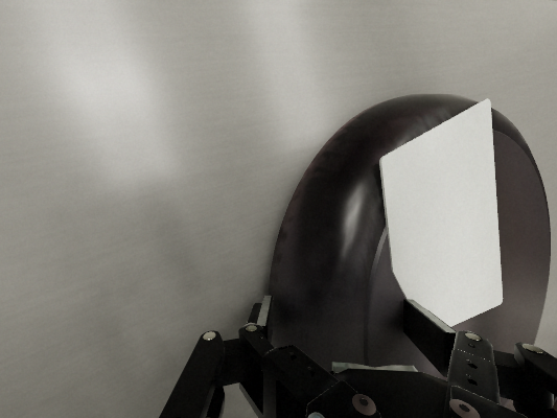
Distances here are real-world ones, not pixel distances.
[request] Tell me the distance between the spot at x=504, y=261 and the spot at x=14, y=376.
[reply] 349mm
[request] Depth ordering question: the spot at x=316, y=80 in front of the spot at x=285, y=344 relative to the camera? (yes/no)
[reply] No
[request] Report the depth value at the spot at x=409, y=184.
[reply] 131mm
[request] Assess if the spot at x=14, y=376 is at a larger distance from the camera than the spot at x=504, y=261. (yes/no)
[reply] No
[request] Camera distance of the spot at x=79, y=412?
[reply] 112mm
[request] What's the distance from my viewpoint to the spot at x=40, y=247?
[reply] 102mm
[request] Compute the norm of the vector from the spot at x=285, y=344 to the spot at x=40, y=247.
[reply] 147mm
